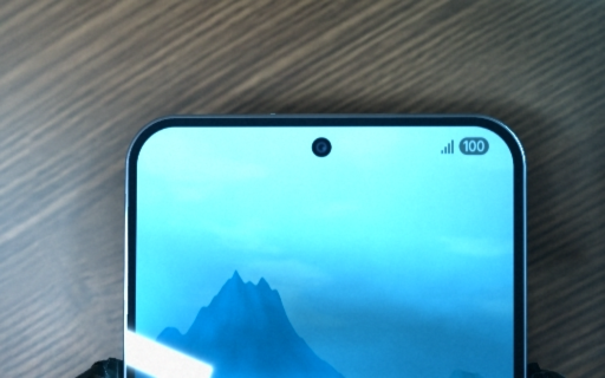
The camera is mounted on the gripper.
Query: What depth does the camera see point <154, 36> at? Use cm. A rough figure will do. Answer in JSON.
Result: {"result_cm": 11}
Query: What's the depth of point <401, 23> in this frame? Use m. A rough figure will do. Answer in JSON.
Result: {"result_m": 0.11}
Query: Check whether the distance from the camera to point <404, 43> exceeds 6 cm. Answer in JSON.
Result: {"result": true}
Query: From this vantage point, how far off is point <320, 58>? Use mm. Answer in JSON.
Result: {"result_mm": 114}
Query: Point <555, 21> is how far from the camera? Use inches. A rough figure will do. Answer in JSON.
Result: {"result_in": 4}
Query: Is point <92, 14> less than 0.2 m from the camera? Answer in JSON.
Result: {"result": true}
